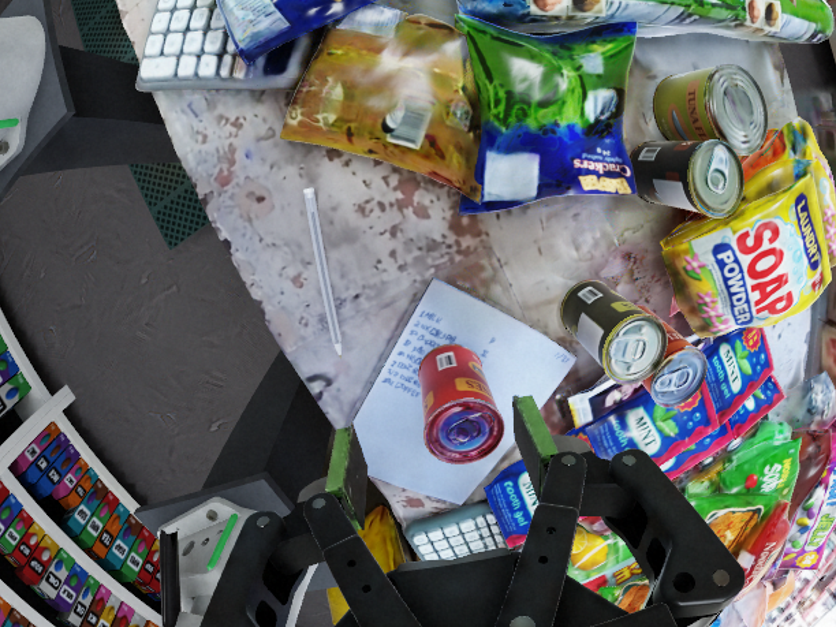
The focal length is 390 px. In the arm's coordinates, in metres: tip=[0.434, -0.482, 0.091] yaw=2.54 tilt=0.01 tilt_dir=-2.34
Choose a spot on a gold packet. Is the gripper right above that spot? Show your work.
Gold packet: pixel (394, 97)
Where the gripper would land: (418, 306)
Error right in the image ≈ 0.007 m, ignoring height (the point only appears left of the landing spot because of the viewpoint)
Error up in the image ≈ 0.152 m
Image right, in the arm's axes = (cos(yaw), sin(yaw)) = (cos(2.54), sin(2.54)) = (-0.824, 0.566)
Image up, in the arm's axes = (-sin(yaw), cos(yaw)) = (-0.566, -0.824)
Move = error right · image right + error up · image up = 0.007 · (-0.824, 0.566) + 0.152 · (-0.566, -0.824) = (-0.092, -0.121) m
Target = tip + move = (0.434, -0.482) + (-0.092, -0.121) = (0.342, -0.603) m
Distance to move = √((-0.092)² + (-0.121)²) = 0.152 m
Lined up (within 0.02 m)? 0.152 ≥ 0.02, so no
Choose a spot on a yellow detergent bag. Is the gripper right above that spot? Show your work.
Yellow detergent bag: pixel (776, 242)
Where the gripper would land: (418, 306)
Error right in the image ≈ 0.271 m
Error up in the image ≈ 0.044 m
Image right, in the arm's axes = (cos(yaw), sin(yaw)) = (cos(2.54), sin(2.54)) = (-0.824, 0.566)
Image up, in the arm's axes = (-sin(yaw), cos(yaw)) = (-0.566, -0.824)
Move = error right · image right + error up · image up = 0.271 · (-0.824, 0.566) + 0.044 · (-0.566, -0.824) = (-0.248, 0.117) m
Target = tip + move = (0.434, -0.482) + (-0.248, 0.117) = (0.186, -0.365) m
Distance to move = √((-0.248)² + 0.117²) = 0.274 m
Lined up (within 0.02 m)? 0.274 ≥ 0.02, so no
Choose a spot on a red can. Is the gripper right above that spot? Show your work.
Red can: pixel (476, 424)
Where the gripper would land: (418, 306)
Error right in the image ≈ 0.024 m
Error up in the image ≈ -0.058 m
Image right, in the arm's axes = (cos(yaw), sin(yaw)) = (cos(2.54), sin(2.54)) = (-0.824, 0.566)
Image up, in the arm's axes = (-sin(yaw), cos(yaw)) = (-0.566, -0.824)
Move = error right · image right + error up · image up = 0.024 · (-0.824, 0.566) + (-0.058) · (-0.566, -0.824) = (0.013, 0.061) m
Target = tip + move = (0.434, -0.482) + (0.013, 0.061) = (0.447, -0.421) m
Distance to move = √(0.013² + 0.061²) = 0.062 m
Lined up (within 0.02 m)? 0.062 ≥ 0.02, so no
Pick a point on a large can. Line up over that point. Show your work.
Large can: pixel (731, 108)
Where the gripper would land: (418, 306)
Error right in the image ≈ 0.249 m
Error up in the image ≈ 0.142 m
Image right, in the arm's axes = (cos(yaw), sin(yaw)) = (cos(2.54), sin(2.54)) = (-0.824, 0.566)
Image up, in the arm's axes = (-sin(yaw), cos(yaw)) = (-0.566, -0.824)
Move = error right · image right + error up · image up = 0.249 · (-0.824, 0.566) + 0.142 · (-0.566, -0.824) = (-0.286, 0.024) m
Target = tip + move = (0.434, -0.482) + (-0.286, 0.024) = (0.148, -0.458) m
Distance to move = √((-0.286)² + 0.024²) = 0.287 m
Lined up already (within 0.02 m)? 0.287 ≥ 0.02, so no
